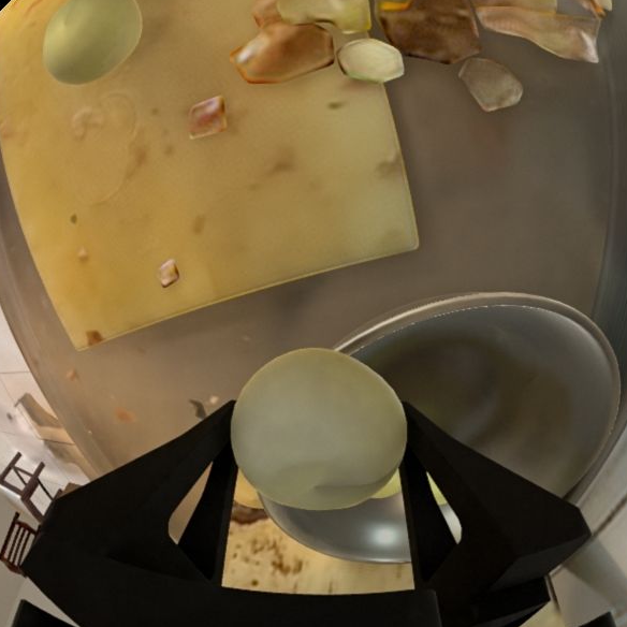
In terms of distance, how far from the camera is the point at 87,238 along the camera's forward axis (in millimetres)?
186

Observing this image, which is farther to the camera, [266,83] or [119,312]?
[119,312]

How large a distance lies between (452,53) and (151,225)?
0.685 feet

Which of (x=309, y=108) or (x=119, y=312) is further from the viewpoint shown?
(x=119, y=312)

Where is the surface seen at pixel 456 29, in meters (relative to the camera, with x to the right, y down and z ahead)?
(0.077, -0.165, 0.120)

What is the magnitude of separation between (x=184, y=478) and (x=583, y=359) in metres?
0.233

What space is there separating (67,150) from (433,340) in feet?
0.972

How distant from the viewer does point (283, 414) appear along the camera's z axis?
0.270 ft

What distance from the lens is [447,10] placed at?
112mm

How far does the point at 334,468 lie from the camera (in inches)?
3.07

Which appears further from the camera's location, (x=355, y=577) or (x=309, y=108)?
(x=355, y=577)

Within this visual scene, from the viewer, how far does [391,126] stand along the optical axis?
0.151m

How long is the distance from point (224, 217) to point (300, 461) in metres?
0.146

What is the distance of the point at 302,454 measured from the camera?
0.252 ft

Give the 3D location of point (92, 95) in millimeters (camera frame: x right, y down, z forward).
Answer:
(-146, -146, 143)

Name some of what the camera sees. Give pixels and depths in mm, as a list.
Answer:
- brown vegetable peel (272, 58): 135 mm
- peeled vegetable (106, 57): 112 mm

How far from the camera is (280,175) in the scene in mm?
167

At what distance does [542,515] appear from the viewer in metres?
0.038
